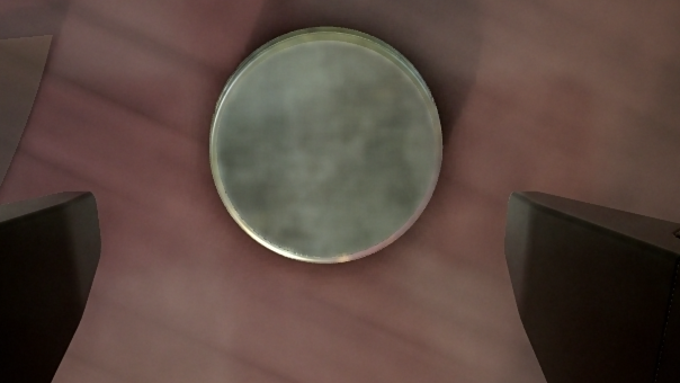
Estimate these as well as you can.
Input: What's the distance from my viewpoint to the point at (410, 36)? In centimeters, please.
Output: Roughly 17.6 centimeters.
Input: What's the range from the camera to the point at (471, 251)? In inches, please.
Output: About 7.3 inches from the camera.
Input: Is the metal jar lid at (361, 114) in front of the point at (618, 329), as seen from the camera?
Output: no
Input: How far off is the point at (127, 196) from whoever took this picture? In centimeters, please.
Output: Roughly 18.0 centimeters.
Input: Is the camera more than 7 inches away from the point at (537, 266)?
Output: no
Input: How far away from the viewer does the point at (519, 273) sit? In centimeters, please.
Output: The camera is 13.0 centimeters from the point at (519, 273).
